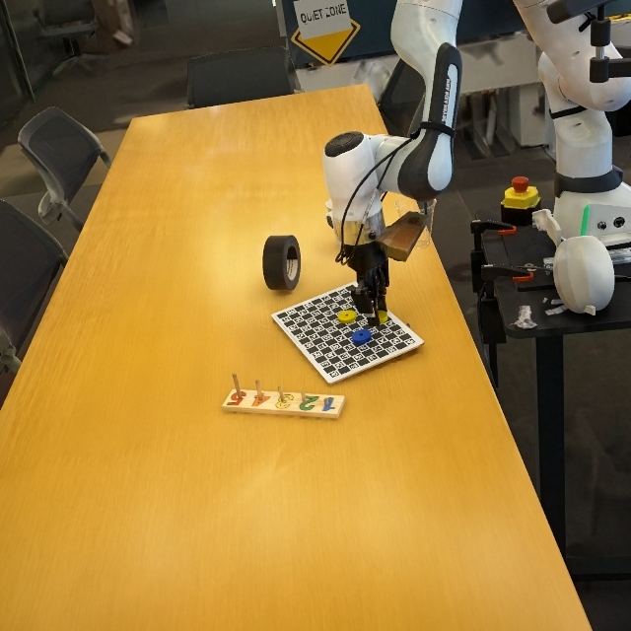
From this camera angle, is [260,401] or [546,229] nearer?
[260,401]

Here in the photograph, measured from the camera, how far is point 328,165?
56.97 inches

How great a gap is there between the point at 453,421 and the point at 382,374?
0.642 feet

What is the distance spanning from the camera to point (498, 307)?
1805mm

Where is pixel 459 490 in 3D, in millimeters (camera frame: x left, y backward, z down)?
(-216, -1294, 262)

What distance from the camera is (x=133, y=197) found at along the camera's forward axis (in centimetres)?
257.0

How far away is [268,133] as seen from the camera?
2933mm

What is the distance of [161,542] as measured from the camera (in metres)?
1.283

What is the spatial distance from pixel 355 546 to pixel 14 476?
622mm

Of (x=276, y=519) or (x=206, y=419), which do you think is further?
(x=206, y=419)

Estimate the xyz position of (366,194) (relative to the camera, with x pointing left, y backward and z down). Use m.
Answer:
(-0.086, -1.462, -0.204)

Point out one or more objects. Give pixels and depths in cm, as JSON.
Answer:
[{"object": "black tape roll", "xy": [279, 251], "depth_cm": 185.4}, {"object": "white rounded shell", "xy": [579, 270], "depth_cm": 155.4}, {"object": "wooden number board", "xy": [284, 407], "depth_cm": 151.9}]

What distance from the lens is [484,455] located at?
4.442ft

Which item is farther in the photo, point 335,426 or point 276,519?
point 335,426

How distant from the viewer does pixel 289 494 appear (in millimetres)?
1337

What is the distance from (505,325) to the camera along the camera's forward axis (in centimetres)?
164.6

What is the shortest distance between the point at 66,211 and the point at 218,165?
1.606 feet

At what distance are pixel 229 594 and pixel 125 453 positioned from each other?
0.398 metres
